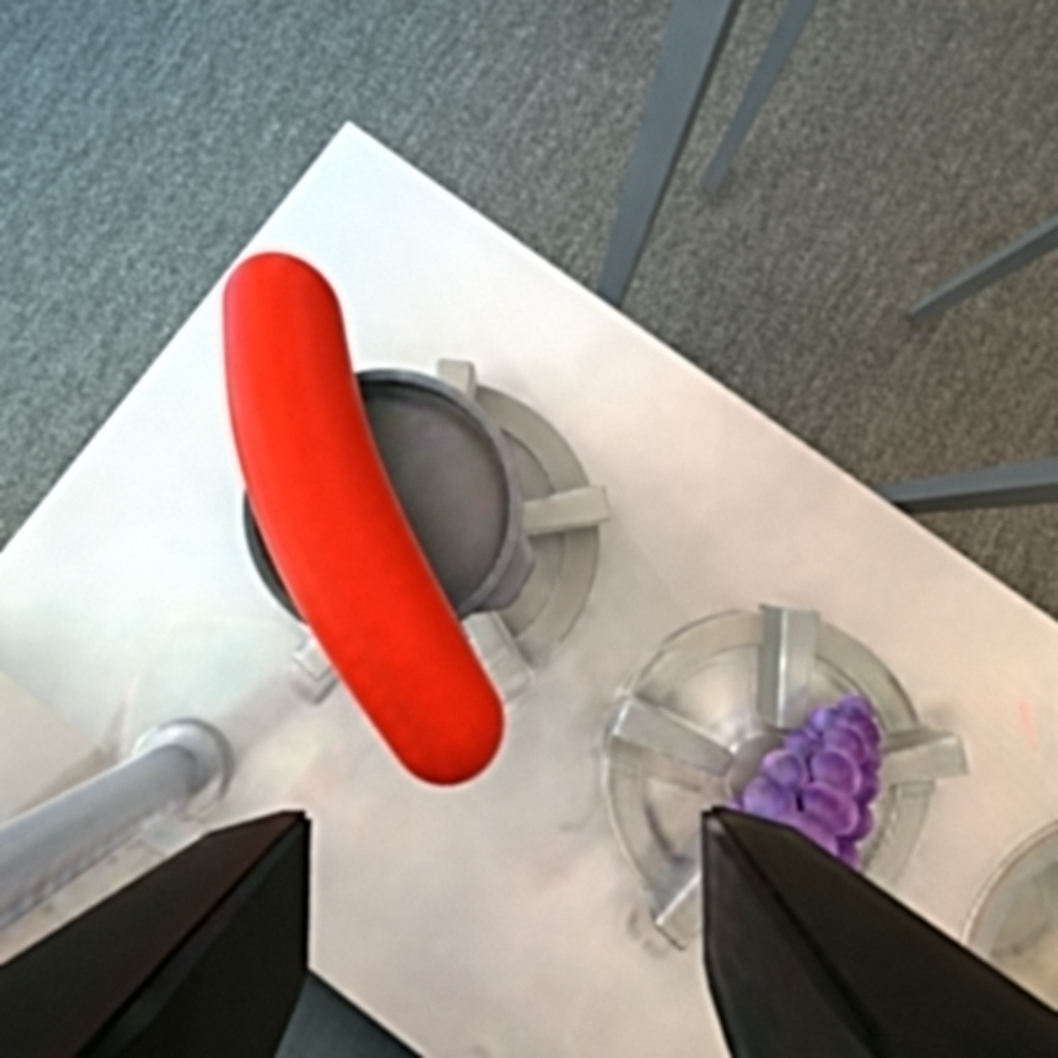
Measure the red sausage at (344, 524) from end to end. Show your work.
Real size ≈ 10.3 cm
Edge pixels: (238, 262), (450, 786)
Size in the image = √((450 − 238)² + (786 − 262)²) = 565 px
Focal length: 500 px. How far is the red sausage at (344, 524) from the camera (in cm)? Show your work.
Distance = focal length × real size ÷ size in the image = 500 × 10.3 ÷ 565 = 9.1 cm
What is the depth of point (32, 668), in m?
0.206
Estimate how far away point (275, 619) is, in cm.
20.8
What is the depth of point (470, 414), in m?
0.115
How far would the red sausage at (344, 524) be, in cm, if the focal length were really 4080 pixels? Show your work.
Distance = focal length × real size ÷ size in the image = 4080 × 10.3 ÷ 565 = 74.4 cm
